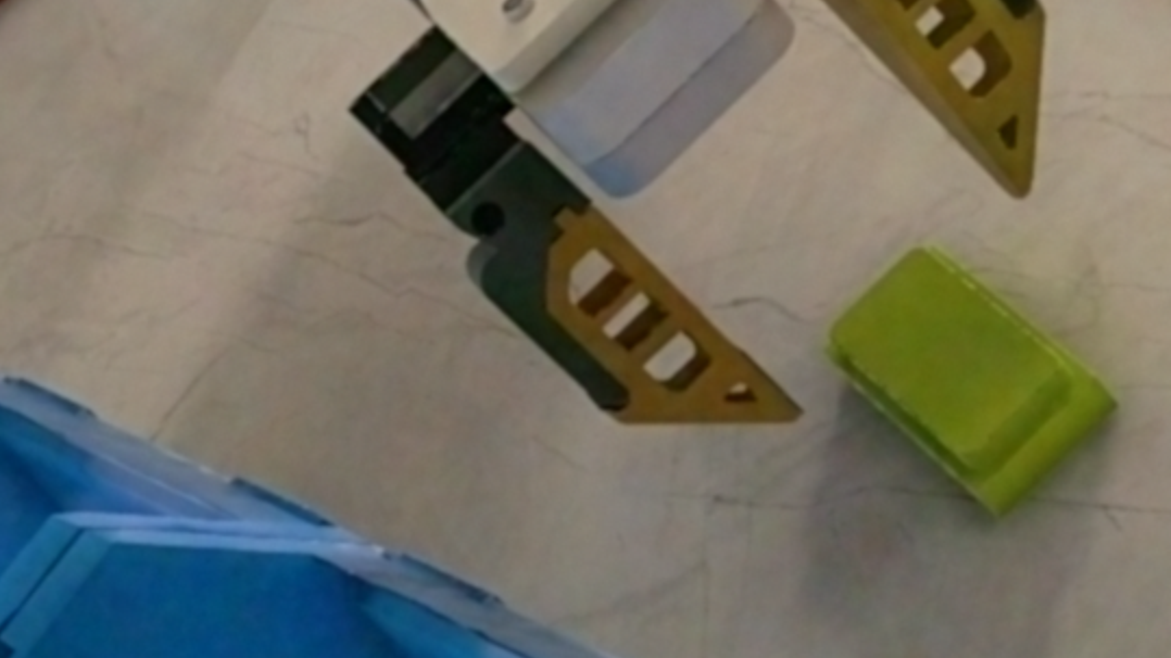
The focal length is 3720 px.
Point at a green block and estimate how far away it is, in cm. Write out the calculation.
Position in the image: (970, 415)
Opposite edges: (910, 436), (1021, 314)
Apparent size = sqrt((1021 - 910)**2 + (436 - 314)**2) = 165 px
Physical size ~ 3.2 cm
Distance from the camera = focal length * physical size / apparent size = 3720 * 3.2 / 165 = 72.1 cm
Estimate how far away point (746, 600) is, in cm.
73.2
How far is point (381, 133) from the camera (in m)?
0.677
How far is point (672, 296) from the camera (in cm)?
66.9
